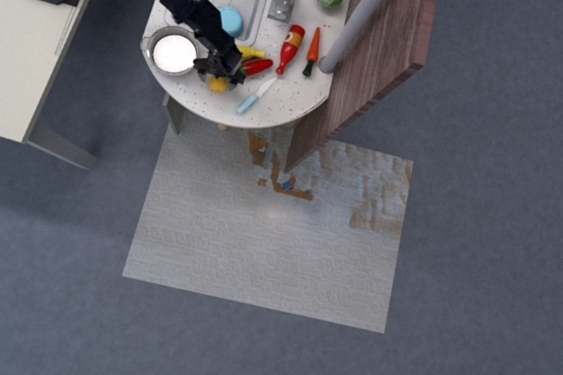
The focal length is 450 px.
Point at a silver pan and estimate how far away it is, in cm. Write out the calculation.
Pixel: (162, 53)
Edges: (157, 30), (190, 70)
Apparent span = √((190 - 157)² + (70 - 30)²) = 52 px
Real span ≈ 10.0 cm
Distance = focal length · real span / apparent span = 450 · 10.0 / 52 = 86.5 cm
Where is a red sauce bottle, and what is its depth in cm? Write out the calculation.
Pixel: (298, 34)
Edges: (278, 74), (299, 25)
Apparent span = √((299 - 278)² + (74 - 25)²) = 53 px
Real span ≈ 11.3 cm
Distance = focal length · real span / apparent span = 450 · 11.3 / 53 = 95.9 cm
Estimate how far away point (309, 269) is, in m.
1.381
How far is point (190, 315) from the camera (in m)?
1.298
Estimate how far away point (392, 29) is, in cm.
61.4
